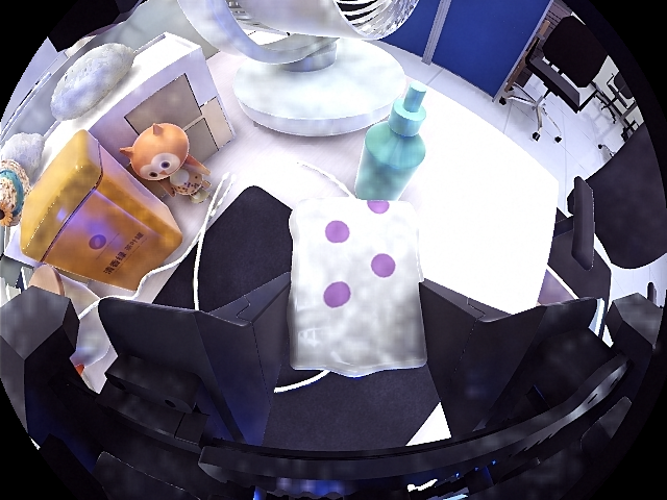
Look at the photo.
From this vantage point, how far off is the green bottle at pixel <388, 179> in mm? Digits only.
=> 163
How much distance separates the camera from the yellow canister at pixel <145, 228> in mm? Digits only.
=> 150
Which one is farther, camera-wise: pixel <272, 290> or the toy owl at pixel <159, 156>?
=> toy owl at pixel <159, 156>
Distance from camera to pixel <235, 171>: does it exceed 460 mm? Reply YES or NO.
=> NO.
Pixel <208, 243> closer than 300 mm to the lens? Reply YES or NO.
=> YES.
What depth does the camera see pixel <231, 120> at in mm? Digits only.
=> 245
